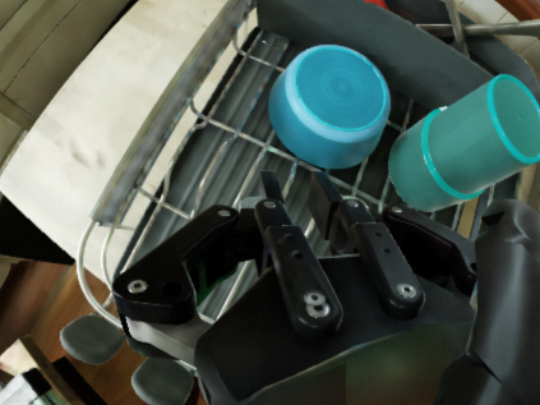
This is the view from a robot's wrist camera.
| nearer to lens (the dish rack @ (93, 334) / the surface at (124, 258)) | dish rack @ (93, 334) |
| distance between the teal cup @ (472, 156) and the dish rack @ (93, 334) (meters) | 0.293 |
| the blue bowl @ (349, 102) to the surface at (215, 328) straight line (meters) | 0.230 |
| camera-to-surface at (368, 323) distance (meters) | 0.076 |
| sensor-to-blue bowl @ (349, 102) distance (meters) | 0.256 |
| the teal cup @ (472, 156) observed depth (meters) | 0.196 |
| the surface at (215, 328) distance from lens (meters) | 0.073 |
